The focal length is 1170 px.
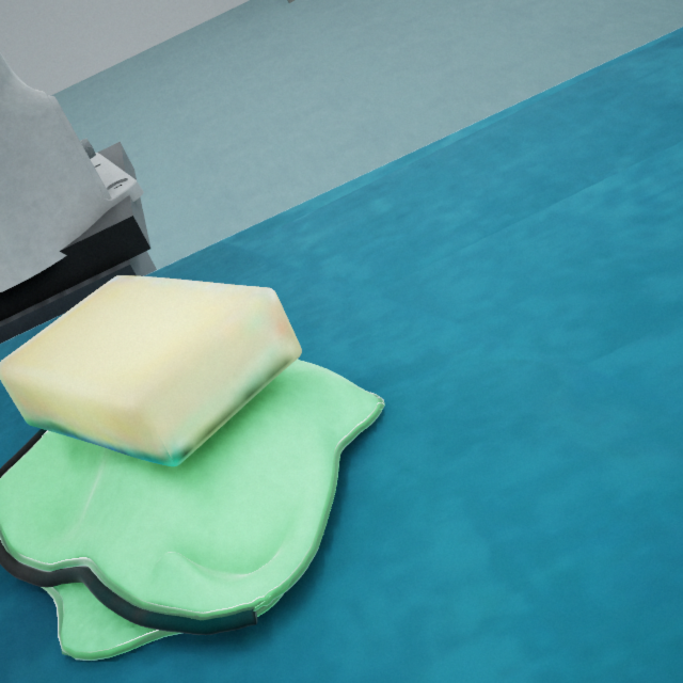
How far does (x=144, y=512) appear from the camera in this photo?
40.6 centimetres

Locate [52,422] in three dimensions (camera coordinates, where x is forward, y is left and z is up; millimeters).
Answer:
(439, 108, -30)

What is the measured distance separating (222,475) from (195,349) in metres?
0.047

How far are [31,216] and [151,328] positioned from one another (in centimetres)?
33.5

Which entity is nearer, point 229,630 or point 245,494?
point 229,630

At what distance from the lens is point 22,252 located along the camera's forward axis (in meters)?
0.723

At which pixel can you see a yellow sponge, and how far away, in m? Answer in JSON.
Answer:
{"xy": [151, 363], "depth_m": 0.396}

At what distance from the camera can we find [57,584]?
0.428 meters

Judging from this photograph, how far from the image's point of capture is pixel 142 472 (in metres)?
0.415

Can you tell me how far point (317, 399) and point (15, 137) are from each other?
14.62 inches

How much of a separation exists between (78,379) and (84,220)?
1.181 feet

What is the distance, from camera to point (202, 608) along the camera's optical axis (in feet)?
1.208

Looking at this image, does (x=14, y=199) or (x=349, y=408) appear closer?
(x=349, y=408)

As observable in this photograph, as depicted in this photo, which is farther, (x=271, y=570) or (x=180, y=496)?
(x=180, y=496)

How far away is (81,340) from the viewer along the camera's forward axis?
0.437 meters

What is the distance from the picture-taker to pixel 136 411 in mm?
382

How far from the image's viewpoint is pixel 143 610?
1.250ft

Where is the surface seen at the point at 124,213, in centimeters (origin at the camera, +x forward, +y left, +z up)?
(74.4, 13.8, 8.1)
